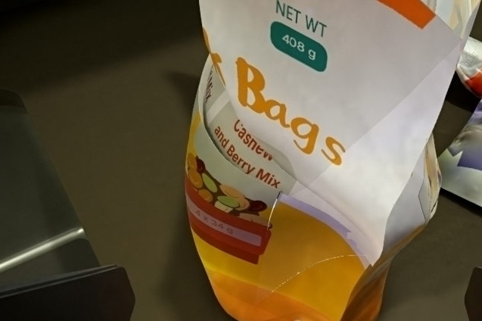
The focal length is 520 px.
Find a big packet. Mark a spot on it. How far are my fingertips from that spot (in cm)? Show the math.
Where the fingertips would meet: pixel (299, 281), depth ≈ 11.3 cm
Big packet: pixel (325, 179), depth ≈ 18.7 cm
Ahead = object depth - fingertip depth = 18.7 - 11.3 = 7.4 cm
Right of the fingertips ≈ 0.8 cm
Down from the fingertips ≈ -2.8 cm
Total distance = √(ahead² + right² + down²) = √(7.4² + 0.8² + (-2.8)²) = 8.0 cm
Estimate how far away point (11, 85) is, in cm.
46.4
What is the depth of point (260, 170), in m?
0.231
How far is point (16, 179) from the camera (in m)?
0.545
